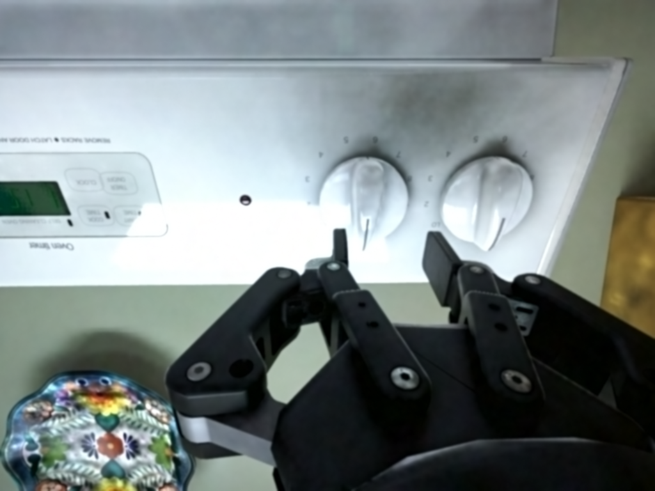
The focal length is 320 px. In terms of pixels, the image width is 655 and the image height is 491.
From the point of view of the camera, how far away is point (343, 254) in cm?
13.5

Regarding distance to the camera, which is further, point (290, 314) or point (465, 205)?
point (465, 205)

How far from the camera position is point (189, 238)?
206mm

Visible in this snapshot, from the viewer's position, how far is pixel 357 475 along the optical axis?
59 millimetres

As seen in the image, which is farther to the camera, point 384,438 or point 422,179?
point 422,179

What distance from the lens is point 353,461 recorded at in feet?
0.20

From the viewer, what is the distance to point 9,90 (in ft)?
0.54

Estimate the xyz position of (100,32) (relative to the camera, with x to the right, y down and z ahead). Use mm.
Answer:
(-148, -139, 211)

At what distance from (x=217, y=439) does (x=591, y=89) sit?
8.92 inches

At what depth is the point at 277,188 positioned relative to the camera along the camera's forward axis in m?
0.19

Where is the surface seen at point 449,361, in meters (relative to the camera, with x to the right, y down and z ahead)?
(0.032, 0.031, 0.085)

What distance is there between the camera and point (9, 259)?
8.32 inches

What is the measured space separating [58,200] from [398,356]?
0.22m

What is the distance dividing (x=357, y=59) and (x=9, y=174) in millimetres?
221

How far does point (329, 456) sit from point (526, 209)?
0.18 m

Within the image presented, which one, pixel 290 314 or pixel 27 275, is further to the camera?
pixel 27 275

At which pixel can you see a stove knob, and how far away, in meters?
[377,200], 0.167 meters

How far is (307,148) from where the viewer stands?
0.589 feet
